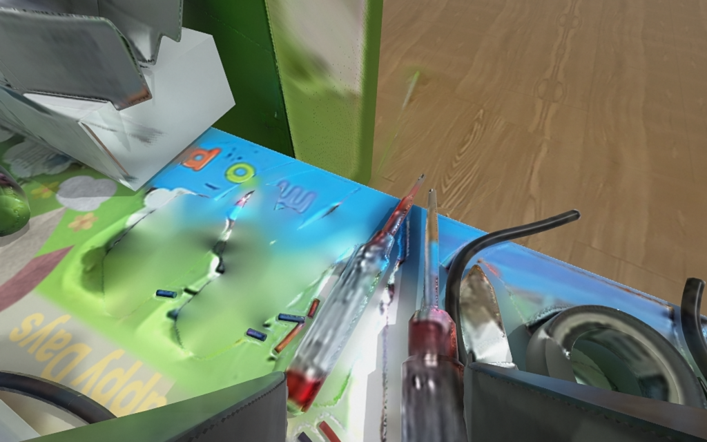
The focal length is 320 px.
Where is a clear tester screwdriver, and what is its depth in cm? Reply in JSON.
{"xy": [358, 274], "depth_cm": 13.8}
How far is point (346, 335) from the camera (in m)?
0.127
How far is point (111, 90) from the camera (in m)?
0.147
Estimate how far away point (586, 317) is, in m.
0.129
